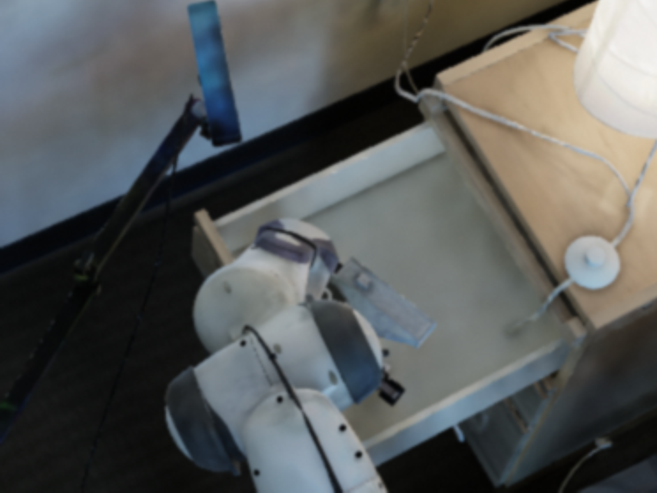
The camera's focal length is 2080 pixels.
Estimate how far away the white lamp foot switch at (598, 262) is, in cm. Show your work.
True size ~ 6.9 cm
Endpoints: (565, 262), (619, 262)
Size in pixels = 619 - 565 = 54 px
Depth = focal length * true size / size in pixels = 2080 * 6.9 / 54 = 265.8 cm
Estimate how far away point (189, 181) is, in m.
3.326
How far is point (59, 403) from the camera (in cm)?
318.8
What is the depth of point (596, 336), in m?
2.594
